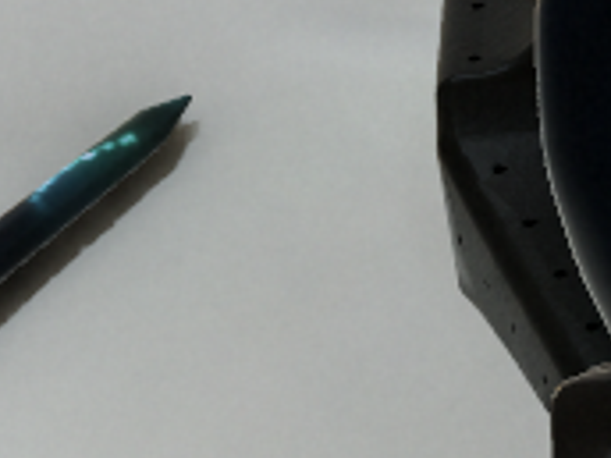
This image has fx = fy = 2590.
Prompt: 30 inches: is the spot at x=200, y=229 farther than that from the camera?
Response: No

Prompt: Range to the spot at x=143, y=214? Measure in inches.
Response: Approx. 19.5 inches

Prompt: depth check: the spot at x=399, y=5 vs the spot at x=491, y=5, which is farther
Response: The spot at x=399, y=5

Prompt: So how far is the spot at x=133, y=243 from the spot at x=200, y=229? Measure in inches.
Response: Approx. 0.5 inches

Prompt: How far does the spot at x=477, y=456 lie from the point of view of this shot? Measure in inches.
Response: Approx. 17.3 inches

